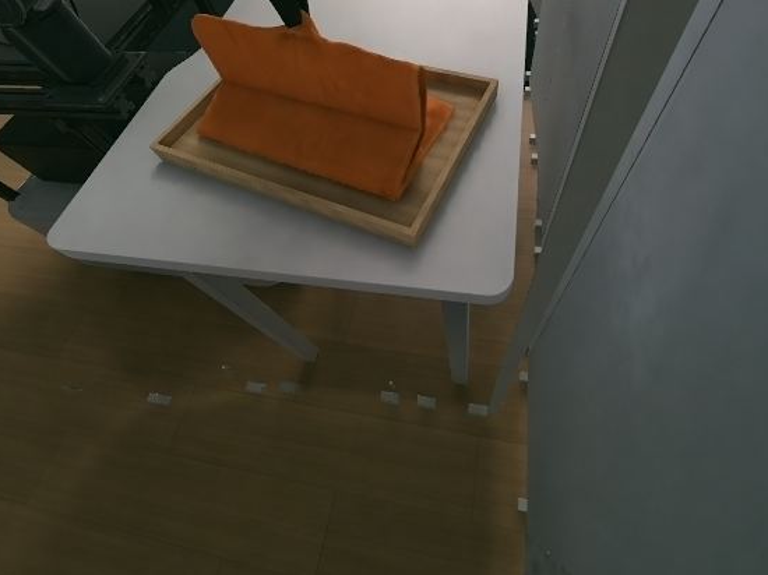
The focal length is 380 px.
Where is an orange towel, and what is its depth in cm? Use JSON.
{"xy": [328, 134], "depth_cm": 47.8}
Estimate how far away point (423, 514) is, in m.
0.930
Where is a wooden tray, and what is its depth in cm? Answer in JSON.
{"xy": [186, 120], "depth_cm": 55.6}
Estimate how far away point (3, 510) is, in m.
1.039
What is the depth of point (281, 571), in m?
0.905
